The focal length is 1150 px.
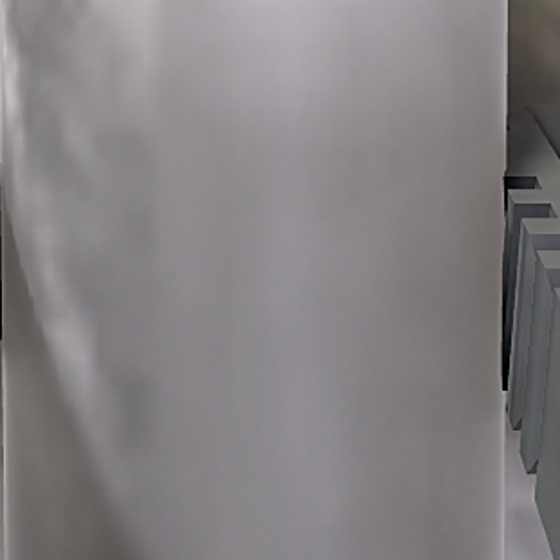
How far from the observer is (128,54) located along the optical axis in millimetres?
57

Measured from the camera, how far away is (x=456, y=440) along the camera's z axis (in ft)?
0.206

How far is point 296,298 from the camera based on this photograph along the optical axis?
57 mm

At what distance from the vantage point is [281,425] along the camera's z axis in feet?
0.191

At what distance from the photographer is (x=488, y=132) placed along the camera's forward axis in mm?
64

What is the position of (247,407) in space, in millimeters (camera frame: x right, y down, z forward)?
(-2, 6, 58)

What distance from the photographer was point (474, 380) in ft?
0.209

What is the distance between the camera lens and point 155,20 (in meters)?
0.056

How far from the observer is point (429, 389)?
6.1 cm

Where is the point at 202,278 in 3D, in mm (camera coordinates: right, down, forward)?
(-4, 0, 57)

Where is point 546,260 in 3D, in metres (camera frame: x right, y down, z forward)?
(0.013, -0.001, 0.057)

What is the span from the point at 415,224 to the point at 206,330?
0.039 feet

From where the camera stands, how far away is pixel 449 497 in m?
0.063
